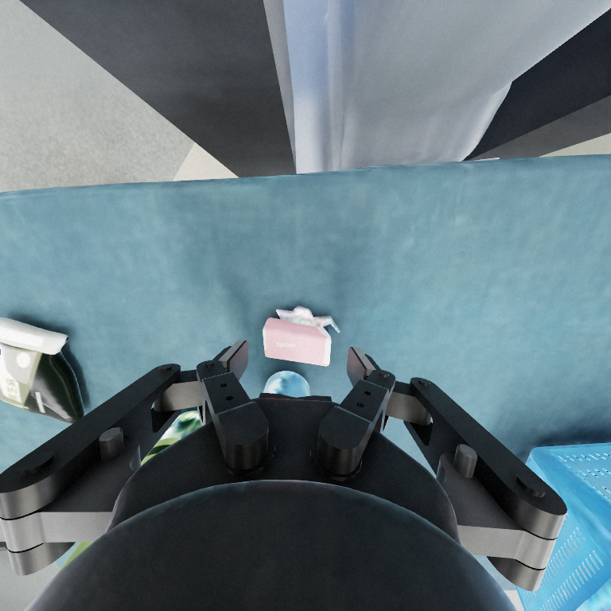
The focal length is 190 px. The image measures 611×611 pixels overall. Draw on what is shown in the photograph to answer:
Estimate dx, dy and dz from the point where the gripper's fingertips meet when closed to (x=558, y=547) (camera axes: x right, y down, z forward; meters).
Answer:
(0.253, 0.198, 0.038)

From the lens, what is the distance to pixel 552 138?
315 mm

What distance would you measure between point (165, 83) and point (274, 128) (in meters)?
0.122

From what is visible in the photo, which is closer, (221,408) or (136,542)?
(136,542)

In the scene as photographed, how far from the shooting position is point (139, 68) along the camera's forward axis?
158 mm

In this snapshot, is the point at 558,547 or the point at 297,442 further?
the point at 558,547

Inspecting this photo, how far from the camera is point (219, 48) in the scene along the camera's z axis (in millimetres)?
145

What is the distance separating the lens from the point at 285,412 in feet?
0.238

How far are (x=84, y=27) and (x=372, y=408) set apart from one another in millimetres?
283

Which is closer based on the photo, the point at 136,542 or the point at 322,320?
the point at 136,542

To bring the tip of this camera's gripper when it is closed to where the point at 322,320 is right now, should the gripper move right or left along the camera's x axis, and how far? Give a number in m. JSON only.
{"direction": "right", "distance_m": 0.021}

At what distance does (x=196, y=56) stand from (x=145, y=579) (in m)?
0.265

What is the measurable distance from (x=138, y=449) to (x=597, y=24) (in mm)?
557

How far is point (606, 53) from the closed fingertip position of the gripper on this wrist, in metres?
0.470

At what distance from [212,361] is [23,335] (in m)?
0.202

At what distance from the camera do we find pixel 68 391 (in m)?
0.186

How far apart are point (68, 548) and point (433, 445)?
4.63 inches

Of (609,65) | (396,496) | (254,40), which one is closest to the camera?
(396,496)

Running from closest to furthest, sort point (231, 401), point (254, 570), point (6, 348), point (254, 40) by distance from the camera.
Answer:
1. point (254, 570)
2. point (231, 401)
3. point (254, 40)
4. point (6, 348)

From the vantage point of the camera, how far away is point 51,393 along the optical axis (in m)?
0.182

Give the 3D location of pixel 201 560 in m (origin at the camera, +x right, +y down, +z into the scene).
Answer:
(-0.010, 0.023, 0.018)

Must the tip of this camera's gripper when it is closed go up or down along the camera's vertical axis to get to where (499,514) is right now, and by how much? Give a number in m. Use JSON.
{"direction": "down", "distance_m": 0.017}

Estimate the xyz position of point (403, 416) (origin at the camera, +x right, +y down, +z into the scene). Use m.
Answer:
(0.050, 0.056, 0.097)

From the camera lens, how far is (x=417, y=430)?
92mm

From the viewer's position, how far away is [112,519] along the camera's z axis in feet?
0.135

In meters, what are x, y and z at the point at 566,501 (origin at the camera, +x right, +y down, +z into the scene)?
(0.245, 0.184, 0.182)

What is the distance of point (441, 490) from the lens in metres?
0.050
